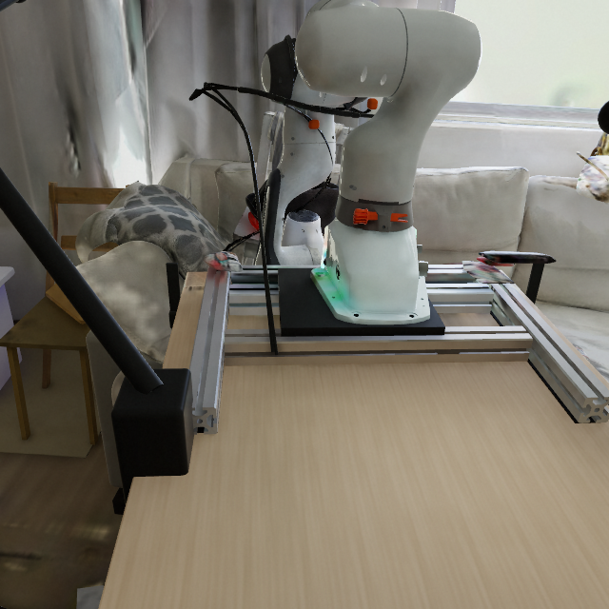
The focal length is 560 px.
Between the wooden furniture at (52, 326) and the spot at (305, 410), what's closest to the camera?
The spot at (305, 410)
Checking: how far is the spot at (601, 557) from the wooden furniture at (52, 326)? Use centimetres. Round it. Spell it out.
One hundred sixty-one centimetres
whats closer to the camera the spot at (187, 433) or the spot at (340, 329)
The spot at (187, 433)
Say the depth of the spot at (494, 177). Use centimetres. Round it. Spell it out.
One hundred sixty-seven centimetres
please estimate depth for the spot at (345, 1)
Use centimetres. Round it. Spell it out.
Eighty-three centimetres
